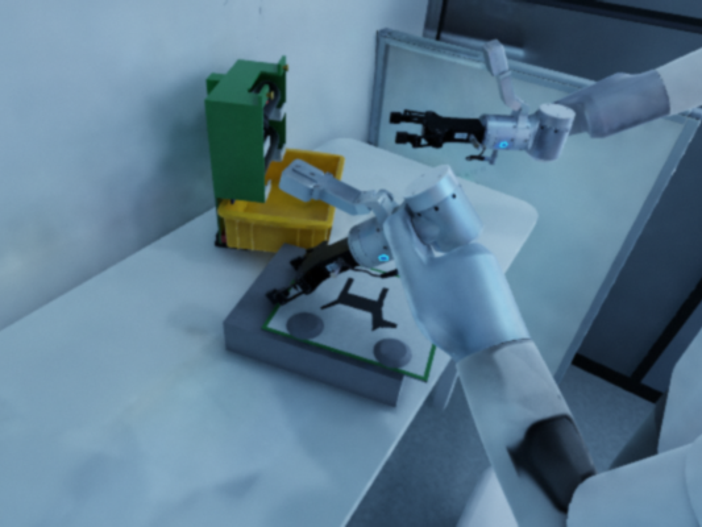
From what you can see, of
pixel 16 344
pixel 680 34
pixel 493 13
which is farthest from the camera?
pixel 493 13

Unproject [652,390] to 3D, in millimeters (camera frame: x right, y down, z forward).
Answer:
(973, 410, 1576)

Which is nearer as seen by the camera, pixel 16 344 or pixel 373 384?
pixel 373 384

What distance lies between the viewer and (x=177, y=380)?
632 mm

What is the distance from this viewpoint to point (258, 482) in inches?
21.21

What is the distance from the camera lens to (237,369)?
654 millimetres

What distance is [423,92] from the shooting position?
1.20 metres

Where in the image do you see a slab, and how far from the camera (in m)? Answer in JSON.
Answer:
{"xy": [250, 314], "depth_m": 0.656}

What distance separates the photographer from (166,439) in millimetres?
568

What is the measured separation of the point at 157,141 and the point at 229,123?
0.17 m

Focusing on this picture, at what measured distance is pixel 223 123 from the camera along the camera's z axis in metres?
0.68

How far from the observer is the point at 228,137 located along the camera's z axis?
2.264 feet

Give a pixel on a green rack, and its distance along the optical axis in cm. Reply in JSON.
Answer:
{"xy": [235, 146], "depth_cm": 69.8}

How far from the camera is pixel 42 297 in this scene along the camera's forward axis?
711 millimetres

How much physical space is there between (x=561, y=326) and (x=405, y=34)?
2.801 feet

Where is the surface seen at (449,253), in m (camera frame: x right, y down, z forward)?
(0.099, -0.010, 0.490)

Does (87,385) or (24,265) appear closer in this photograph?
(87,385)

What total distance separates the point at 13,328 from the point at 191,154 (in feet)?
1.24

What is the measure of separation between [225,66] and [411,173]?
0.47m
